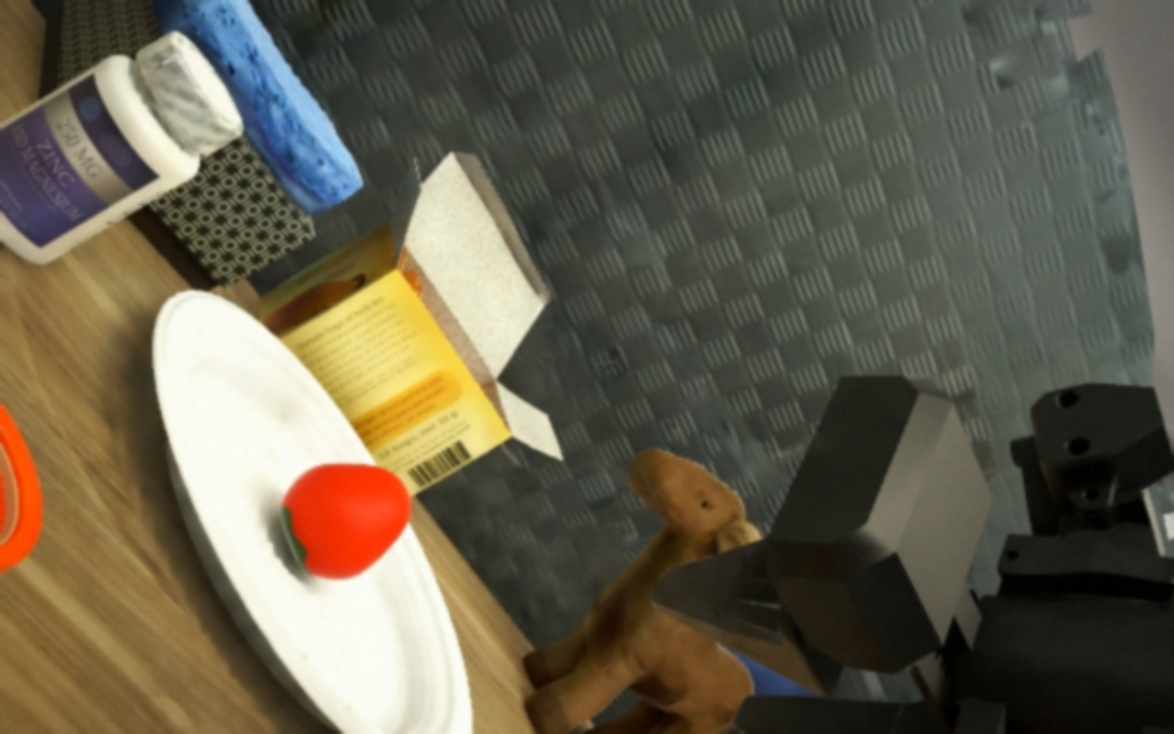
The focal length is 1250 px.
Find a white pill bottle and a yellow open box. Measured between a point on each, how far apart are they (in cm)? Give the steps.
White pill bottle: at (72, 164), depth: about 40.1 cm
Yellow open box: at (422, 391), depth: about 61.6 cm
Difference in the image plane: about 11.4 cm
Depth difference = 61.6 - 40.1 = 21.5 cm
Total distance = sqrt(difference in the image plane^2 + depth difference^2) = sqrt(11.4^2 + 21.5^2) = 24.3 cm
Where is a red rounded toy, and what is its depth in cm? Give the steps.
Location: (342, 512)
Edges: (282, 521), (409, 521)
Size in the image = 409 - 282 = 127 px
Actual size: about 4.9 cm
Depth = focal length * actual size / size in the image = 1250 * 4.9 / 127 = 48.2 cm
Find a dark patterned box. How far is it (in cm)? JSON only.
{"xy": [191, 265], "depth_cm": 55.0}
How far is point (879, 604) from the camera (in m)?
0.268
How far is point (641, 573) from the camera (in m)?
0.708
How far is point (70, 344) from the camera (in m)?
0.418
